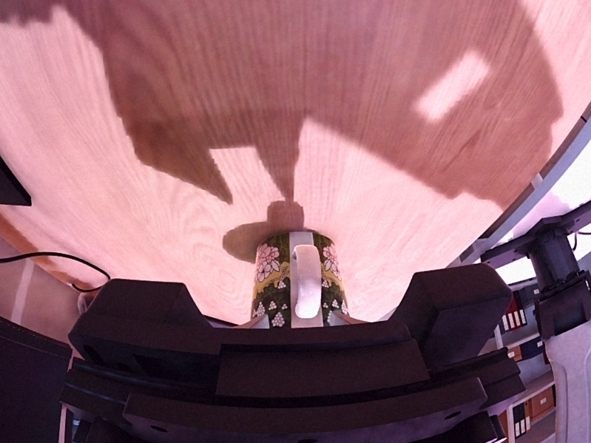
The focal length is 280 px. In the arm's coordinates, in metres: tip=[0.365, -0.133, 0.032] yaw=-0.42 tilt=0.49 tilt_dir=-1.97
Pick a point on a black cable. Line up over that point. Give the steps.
Black cable: at (12, 258)
Going straight down, the gripper lands at: (294, 208)
Error right in the image ≈ -0.256 m
Error up in the image ≈ 0.008 m (as if seen from straight overhead; perspective puts the point's pixel below the landing spot)
Image right, in the arm's axes = (cos(yaw), sin(yaw)) = (cos(-0.42), sin(-0.42)) = (0.913, -0.408)
Image up, in the arm's axes = (-sin(yaw), cos(yaw)) = (0.408, 0.913)
Move = error right × image right + error up × image up = -0.256 × (0.913, -0.408) + 0.008 × (0.408, 0.913) = (-0.230, 0.112) m
Target = tip + move = (0.365, -0.133) + (-0.230, 0.112) = (0.135, -0.021) m
Distance to move = √((-0.230)² + 0.112²) = 0.256 m
Already lined up (within 0.02 m)? 0.256 ≥ 0.02, so no
